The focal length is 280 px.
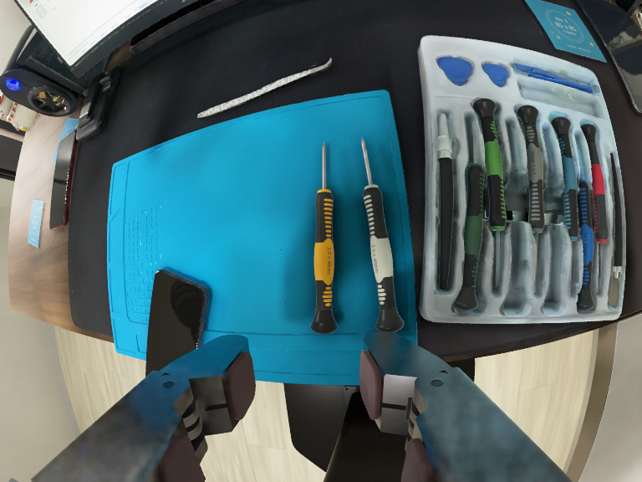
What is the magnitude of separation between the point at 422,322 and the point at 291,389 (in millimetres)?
642

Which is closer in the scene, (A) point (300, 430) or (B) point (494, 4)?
(B) point (494, 4)

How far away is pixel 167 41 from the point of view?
10.86 inches

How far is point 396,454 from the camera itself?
1.184 feet

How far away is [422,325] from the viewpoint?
0.183 metres

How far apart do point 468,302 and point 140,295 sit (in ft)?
0.968

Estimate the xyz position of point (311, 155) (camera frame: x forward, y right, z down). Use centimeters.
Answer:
(20.9, -0.7, -6.7)

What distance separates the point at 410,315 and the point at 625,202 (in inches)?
9.39

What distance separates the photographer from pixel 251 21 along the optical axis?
0.243 m

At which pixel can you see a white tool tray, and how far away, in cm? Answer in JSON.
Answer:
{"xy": [506, 303], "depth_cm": 16.8}

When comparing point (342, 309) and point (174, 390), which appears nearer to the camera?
point (174, 390)

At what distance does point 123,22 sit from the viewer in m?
0.172

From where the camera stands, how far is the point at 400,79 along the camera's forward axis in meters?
0.199

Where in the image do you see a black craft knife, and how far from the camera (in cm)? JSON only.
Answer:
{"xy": [446, 217], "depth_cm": 16.8}

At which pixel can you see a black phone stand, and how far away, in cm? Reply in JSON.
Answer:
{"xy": [91, 124], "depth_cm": 28.1}

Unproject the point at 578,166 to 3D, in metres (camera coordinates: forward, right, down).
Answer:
(0.144, 0.200, -0.058)

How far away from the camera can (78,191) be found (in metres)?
0.292

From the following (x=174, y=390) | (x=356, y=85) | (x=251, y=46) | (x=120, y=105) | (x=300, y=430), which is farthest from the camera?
(x=300, y=430)

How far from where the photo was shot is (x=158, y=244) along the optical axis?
0.240 m

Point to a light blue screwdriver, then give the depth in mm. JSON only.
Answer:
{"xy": [562, 122], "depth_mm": 147}

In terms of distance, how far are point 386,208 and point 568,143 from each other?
0.164 m
